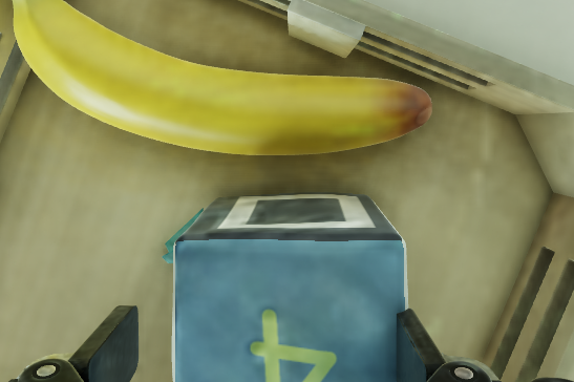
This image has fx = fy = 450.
Q1. camera image wise should i go up or down to be aiming at the banana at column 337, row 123
A1. Up

Q2. The surface at column 0, row 195: nearer than 4 inches to the end effector's fingertips?
A2. No

Q3. What's the along-axis gap between the gripper tips and the banana?
A3. 0.8 inches

Q4. Is the banana left or right of the gripper, and by how much?
A4. 1.1 inches to the right

